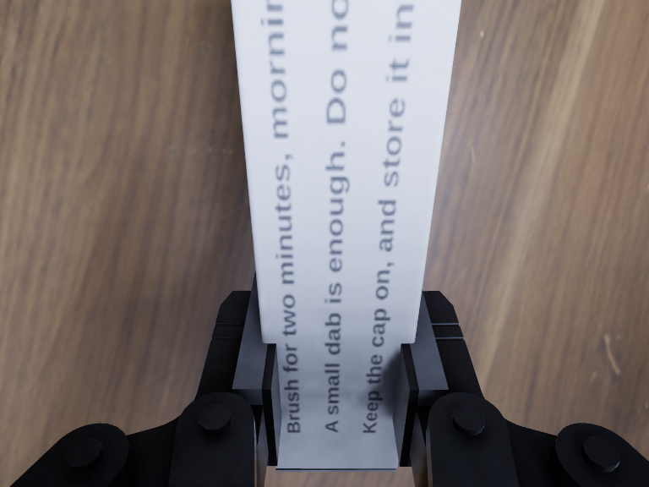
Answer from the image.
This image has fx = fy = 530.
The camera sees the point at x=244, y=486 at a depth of seven centimetres.
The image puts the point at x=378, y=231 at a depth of eight centimetres.
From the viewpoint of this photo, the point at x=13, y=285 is twenty-three centimetres away.
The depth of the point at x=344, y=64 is seven centimetres.
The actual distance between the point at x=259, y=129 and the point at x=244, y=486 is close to five centimetres.
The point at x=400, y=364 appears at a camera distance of ten centimetres.
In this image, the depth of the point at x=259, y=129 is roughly seven centimetres.
